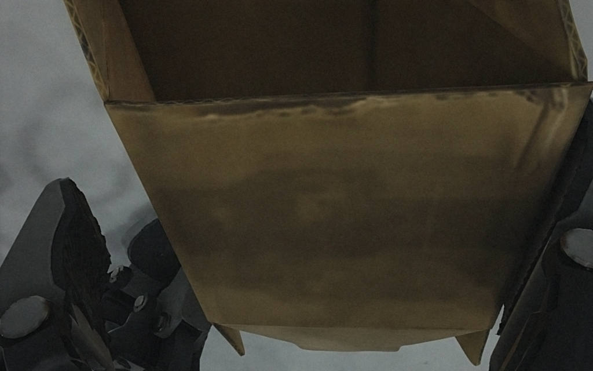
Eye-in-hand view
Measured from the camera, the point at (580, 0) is 13.8 cm away.
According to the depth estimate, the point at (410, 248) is 10.6 cm from the camera.
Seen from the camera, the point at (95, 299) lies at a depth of 10.8 cm.
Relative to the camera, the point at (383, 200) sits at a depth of 9.6 cm.
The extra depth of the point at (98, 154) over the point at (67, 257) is 10.3 cm.
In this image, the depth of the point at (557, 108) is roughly 7.7 cm.
